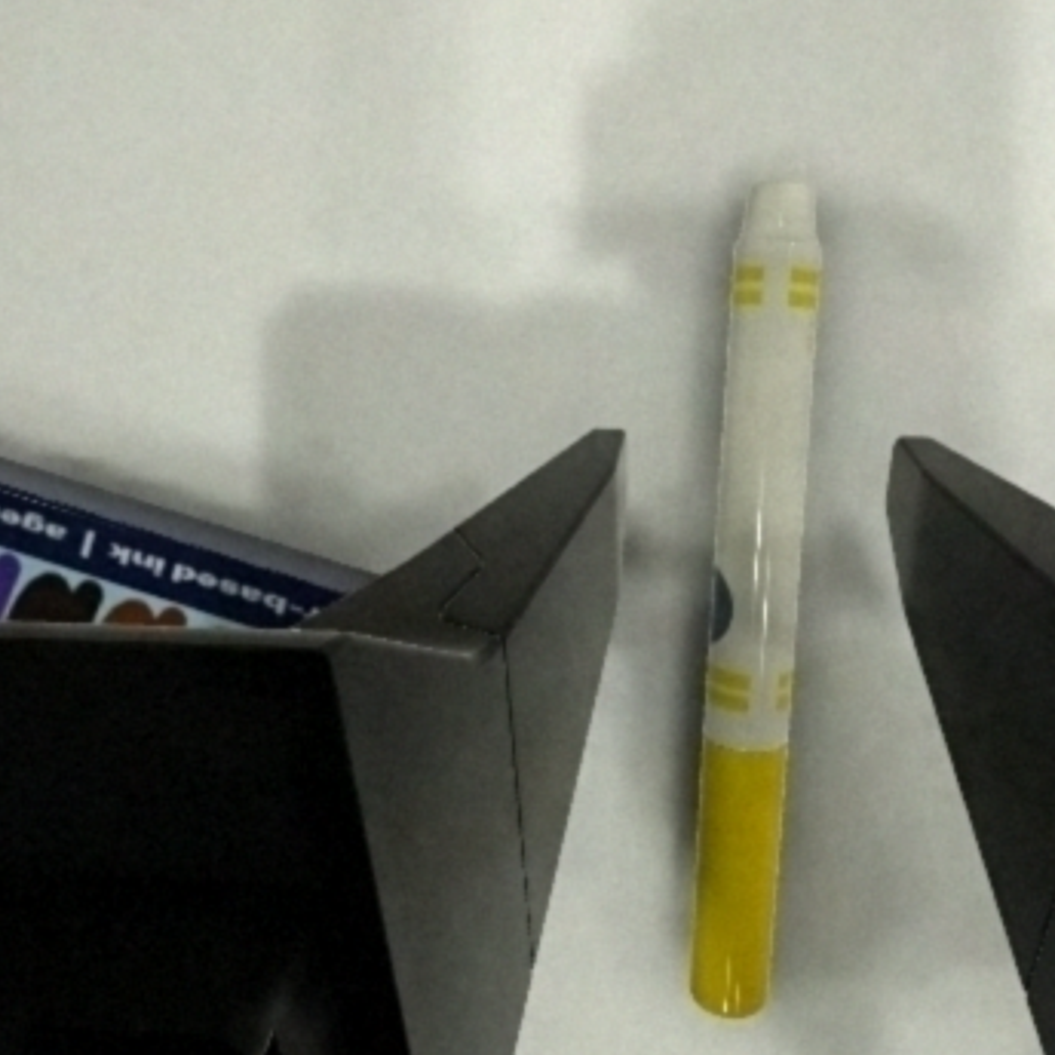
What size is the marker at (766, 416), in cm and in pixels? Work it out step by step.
Real size ~ 9.2 cm
Endpoints: (744, 751), (782, 181)
Size in pixels = sqrt((782 - 744)**2 + (751 - 181)**2) = 571 px
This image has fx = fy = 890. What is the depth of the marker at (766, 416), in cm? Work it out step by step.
Distance = focal length * real size / size in pixels = 890 * 9.2 / 571 = 14.3 cm
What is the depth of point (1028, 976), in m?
0.076
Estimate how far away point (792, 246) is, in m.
0.141
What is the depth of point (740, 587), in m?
0.144
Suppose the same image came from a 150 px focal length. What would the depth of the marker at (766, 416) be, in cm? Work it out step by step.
Distance = focal length * real size / size in pixels = 150 * 9.2 / 571 = 2.4 cm
